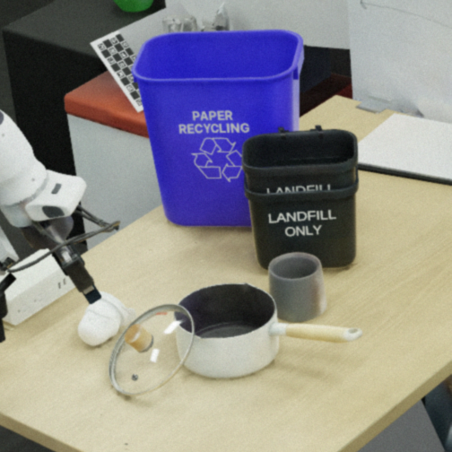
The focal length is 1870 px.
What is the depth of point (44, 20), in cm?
472.0
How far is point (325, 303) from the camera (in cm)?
308.0
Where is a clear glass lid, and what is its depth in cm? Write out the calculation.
Location: (156, 341)
Endpoints: (114, 388), (189, 313)
Apparent size = sqrt((189 - 114)^2 + (388 - 313)^2) = 106 px
True size ≈ 16.8 cm
Depth = focal length * true size / apparent size = 1870 * 16.8 / 106 = 296.4 cm
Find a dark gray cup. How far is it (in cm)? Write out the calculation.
Location: (303, 281)
Endpoints: (292, 253), (301, 321)
Apparent size = sqrt((301 - 292)^2 + (321 - 253)^2) = 69 px
True size ≈ 11.9 cm
Depth = focal length * true size / apparent size = 1870 * 11.9 / 69 = 322.5 cm
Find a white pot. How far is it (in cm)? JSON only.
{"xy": [247, 332], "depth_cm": 304.9}
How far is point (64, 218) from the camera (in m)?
2.762
